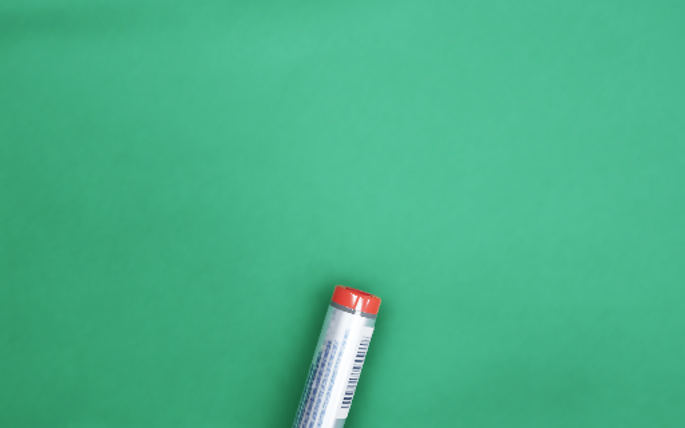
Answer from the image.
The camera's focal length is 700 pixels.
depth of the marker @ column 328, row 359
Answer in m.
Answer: 0.236 metres.
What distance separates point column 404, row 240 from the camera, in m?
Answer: 0.252 metres.
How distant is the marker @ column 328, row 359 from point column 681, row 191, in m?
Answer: 0.136 metres.
